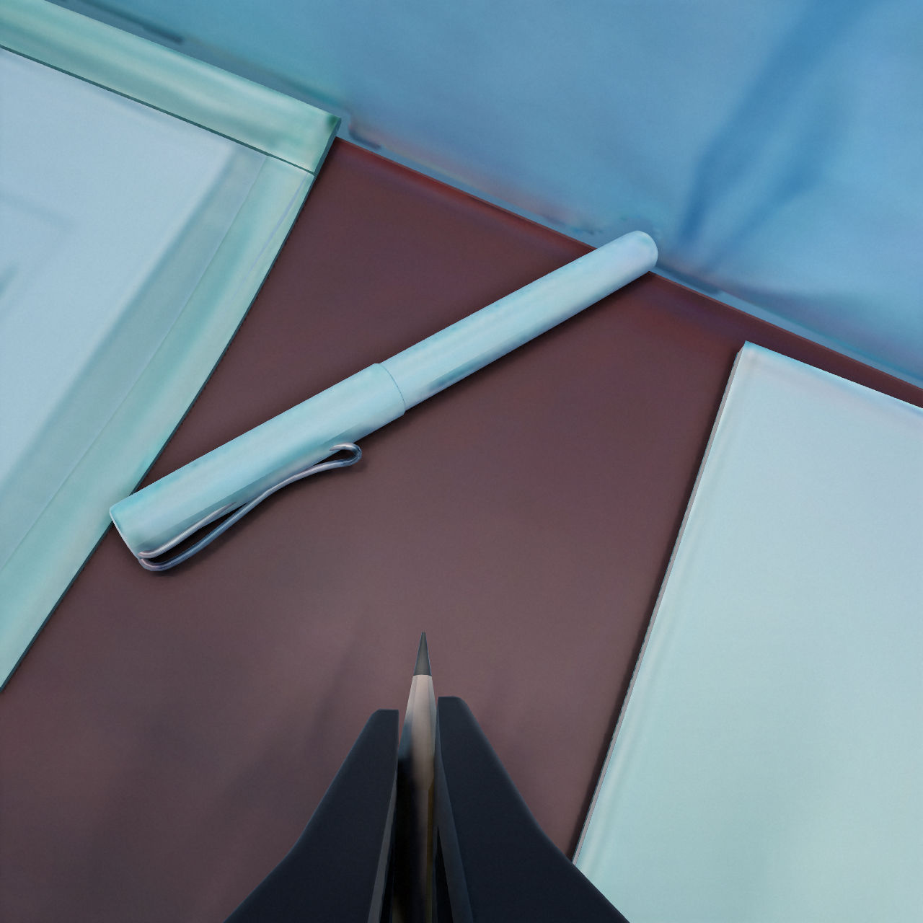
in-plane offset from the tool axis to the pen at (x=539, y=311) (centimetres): 2.7 to the right, 2.3 up
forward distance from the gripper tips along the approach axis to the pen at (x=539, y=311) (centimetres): 10.9
